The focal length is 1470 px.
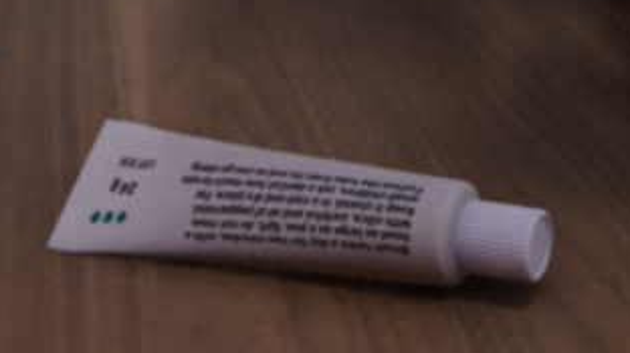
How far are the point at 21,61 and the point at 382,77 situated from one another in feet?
0.40

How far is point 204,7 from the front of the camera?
53.2 centimetres

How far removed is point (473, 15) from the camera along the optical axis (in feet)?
1.66

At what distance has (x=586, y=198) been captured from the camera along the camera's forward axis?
37.2cm

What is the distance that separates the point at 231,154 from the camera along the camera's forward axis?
360 mm

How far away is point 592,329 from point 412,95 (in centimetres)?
14.3

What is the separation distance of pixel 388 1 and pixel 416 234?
21.5cm

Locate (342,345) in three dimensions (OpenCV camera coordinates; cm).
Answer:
(0.6, 3.6, 31.8)

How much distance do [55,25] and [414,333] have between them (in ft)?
0.82

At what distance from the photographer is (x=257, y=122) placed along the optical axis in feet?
1.42

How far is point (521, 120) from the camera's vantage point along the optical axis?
420mm

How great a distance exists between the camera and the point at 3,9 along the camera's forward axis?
1.788 ft

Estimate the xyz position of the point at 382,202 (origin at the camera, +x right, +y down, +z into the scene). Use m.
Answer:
(0.015, 0.006, 0.330)

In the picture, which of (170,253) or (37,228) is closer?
(170,253)

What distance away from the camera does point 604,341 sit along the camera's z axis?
31.0cm

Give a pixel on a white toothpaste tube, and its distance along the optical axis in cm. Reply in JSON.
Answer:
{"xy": [180, 182], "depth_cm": 36.0}
